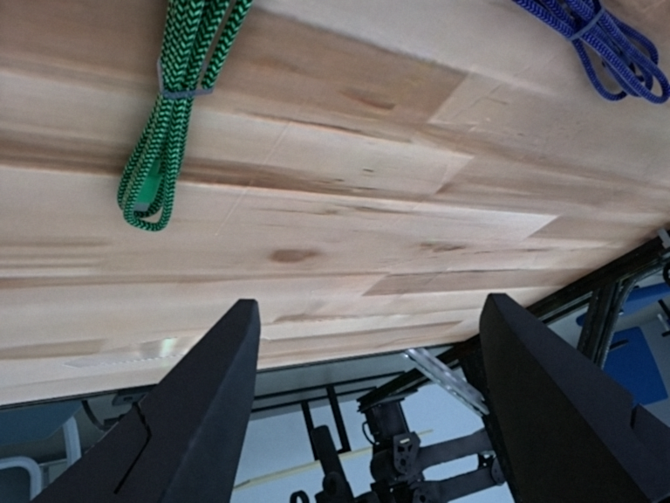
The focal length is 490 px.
How far from the camera would you say the surface at 448,279 is? In cm, please.

43.4 cm

depth from camera for the surface at 34,148
In cm, please.

17.2 cm

The surface at 300,228 or the surface at 599,217, farther from camera?

the surface at 599,217

